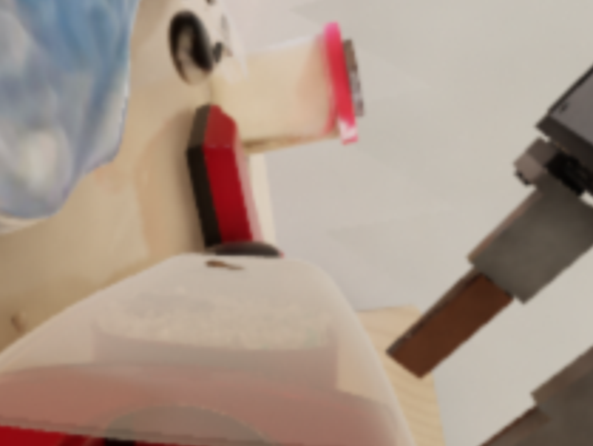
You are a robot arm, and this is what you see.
Prompt: If I'm looking through this camera, how far away is the red stick vacuum at (103, 367)?
Response: 13.2 centimeters

Prompt: Roughly how far is the point at (492, 240) from the red stick vacuum at (103, 367) in the actual scene?
Response: 15.6 centimeters

Prompt: i need the depth for the point at (86, 225)
Response: 26.4 centimeters

Prompt: Quick one: depth of the point at (177, 140)?
Response: 43.3 centimeters

Prompt: Can you estimate how far the point at (78, 282) is from the point at (86, 225)?
Response: 2.9 centimeters

